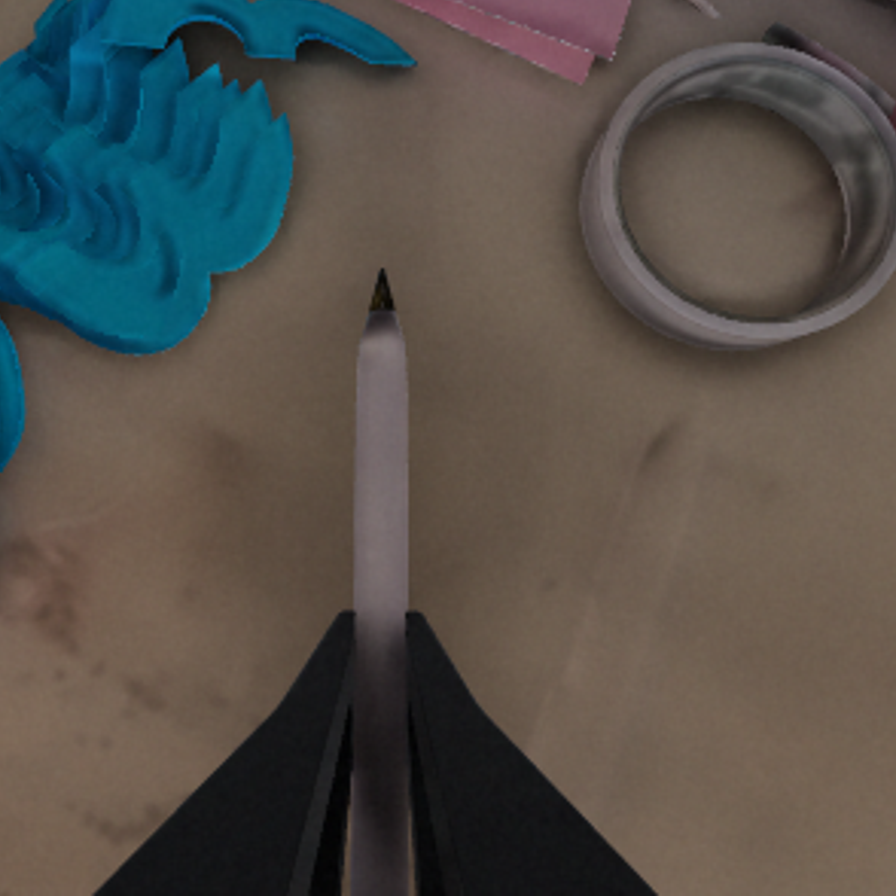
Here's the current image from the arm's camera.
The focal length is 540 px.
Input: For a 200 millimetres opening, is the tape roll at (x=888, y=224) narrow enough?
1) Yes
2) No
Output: 1
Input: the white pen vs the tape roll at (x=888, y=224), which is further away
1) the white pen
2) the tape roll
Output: 2
